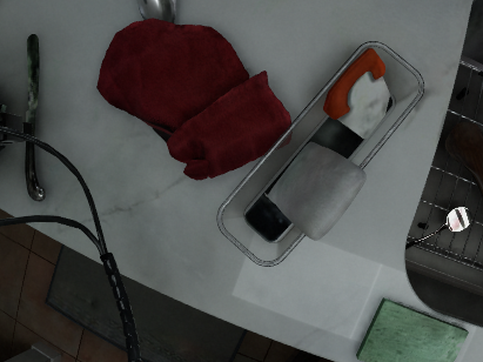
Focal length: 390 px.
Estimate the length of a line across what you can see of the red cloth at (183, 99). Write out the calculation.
True span ≈ 12.3 cm
Edges: (154, 131), (232, 48)
Span in the image = √((232 - 154)² + (131 - 48)²) = 114 px
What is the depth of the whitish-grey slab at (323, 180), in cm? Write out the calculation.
True span ≈ 6.8 cm
Edges: (289, 219), (344, 157)
Span in the image = √((344 - 289)² + (219 - 157)²) = 83 px
Depth = focal length × true span / span in the image = 390 × 6.8 / 83 = 32.0 cm
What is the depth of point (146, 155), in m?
0.421
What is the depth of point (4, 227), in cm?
147.0
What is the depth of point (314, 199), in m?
0.306
